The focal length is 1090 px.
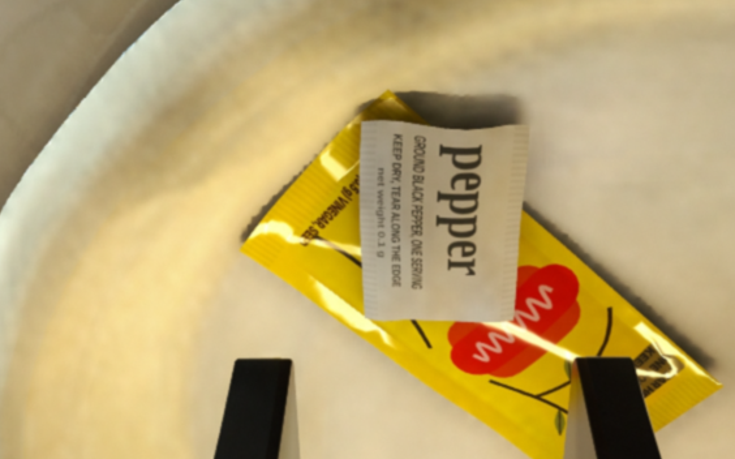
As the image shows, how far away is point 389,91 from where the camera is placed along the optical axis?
157 mm

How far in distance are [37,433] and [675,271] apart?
0.105 metres

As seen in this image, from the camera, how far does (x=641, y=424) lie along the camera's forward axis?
11.5cm

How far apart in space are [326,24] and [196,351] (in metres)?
0.073

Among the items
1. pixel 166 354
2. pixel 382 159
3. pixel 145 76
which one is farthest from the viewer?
pixel 166 354

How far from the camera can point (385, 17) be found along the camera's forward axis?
136 millimetres

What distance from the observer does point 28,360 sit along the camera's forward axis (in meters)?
0.162

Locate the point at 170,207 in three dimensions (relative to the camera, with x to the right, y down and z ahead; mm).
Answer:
(-28, -3, 154)

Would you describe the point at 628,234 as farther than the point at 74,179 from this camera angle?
Yes

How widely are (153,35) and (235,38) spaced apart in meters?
0.011

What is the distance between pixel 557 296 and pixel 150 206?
0.066 m

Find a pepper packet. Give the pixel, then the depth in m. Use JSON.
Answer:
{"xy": [420, 227], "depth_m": 0.165}

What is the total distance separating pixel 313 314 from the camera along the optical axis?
0.181 metres

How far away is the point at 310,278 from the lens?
17.5 centimetres

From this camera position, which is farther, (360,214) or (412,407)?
(412,407)

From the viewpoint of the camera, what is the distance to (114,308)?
0.540ft

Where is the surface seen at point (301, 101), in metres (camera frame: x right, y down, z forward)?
(-0.009, -0.017, 0.147)

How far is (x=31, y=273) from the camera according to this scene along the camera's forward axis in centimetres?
15.3
